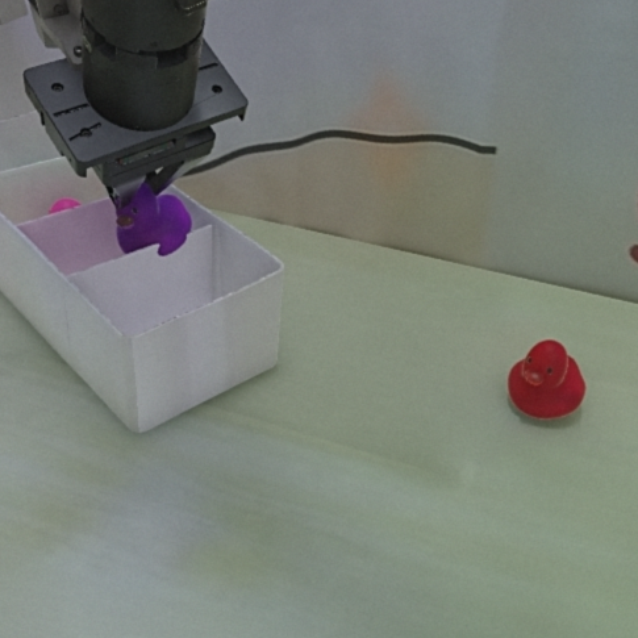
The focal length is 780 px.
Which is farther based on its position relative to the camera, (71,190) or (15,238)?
(71,190)

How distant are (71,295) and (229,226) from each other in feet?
0.365

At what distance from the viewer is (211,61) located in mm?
434

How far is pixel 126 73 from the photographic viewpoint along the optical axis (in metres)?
0.365

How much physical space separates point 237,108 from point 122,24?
0.308 ft

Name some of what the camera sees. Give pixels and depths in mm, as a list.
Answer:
- purple rubber duck [151, 228]: 498 mm
- red rubber duck [557, 387]: 484 mm

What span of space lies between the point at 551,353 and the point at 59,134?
0.305 meters

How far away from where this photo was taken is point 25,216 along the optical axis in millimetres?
590

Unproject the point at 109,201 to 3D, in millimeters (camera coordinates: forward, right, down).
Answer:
(546, -145, -82)

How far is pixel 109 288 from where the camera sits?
0.492 meters

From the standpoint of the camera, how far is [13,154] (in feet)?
2.090

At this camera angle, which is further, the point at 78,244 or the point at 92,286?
the point at 78,244

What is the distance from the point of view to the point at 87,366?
1.589 feet

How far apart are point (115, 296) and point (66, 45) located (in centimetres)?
15.6

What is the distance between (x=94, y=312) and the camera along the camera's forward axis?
1.454 feet

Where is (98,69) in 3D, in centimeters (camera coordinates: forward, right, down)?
(37.2, -10.4, -11.8)

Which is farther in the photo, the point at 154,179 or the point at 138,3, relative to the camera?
the point at 154,179

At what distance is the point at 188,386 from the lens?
472 millimetres
